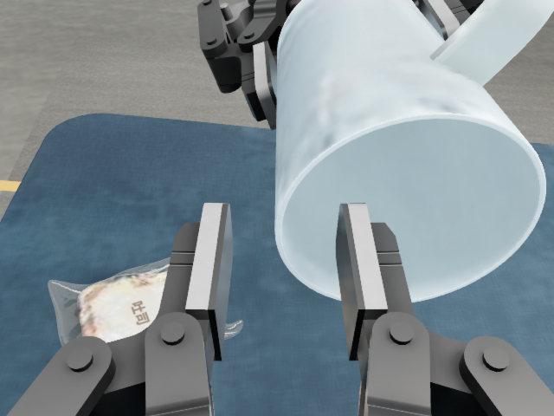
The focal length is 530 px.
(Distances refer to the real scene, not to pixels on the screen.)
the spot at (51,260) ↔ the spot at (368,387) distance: 43.6 centimeters
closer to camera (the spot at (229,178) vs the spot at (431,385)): The spot at (431,385)
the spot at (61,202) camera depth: 53.4 centimeters
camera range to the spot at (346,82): 14.5 centimeters
